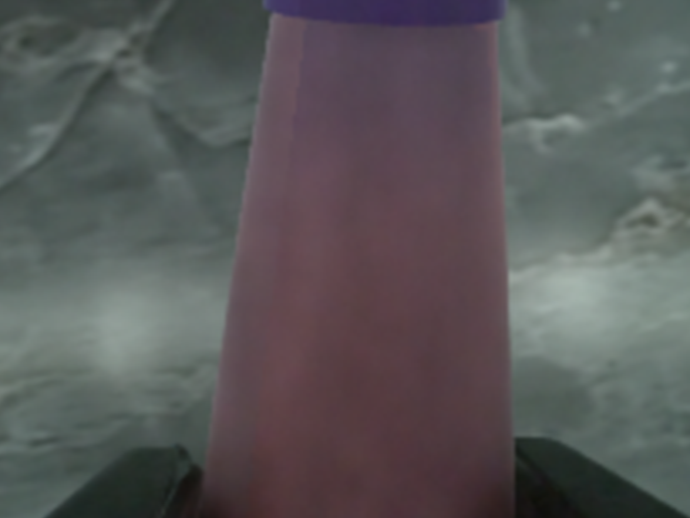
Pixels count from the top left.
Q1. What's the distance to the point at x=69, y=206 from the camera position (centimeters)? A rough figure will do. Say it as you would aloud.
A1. thirteen centimetres

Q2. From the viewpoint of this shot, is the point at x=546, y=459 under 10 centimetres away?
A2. yes

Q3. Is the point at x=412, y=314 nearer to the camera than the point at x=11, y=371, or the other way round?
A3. the point at x=412, y=314

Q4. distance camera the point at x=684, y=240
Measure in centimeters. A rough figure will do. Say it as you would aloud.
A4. thirteen centimetres

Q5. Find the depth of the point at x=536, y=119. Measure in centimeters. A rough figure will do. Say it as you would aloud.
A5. thirteen centimetres

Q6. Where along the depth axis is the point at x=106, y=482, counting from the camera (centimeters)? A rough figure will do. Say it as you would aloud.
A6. seven centimetres

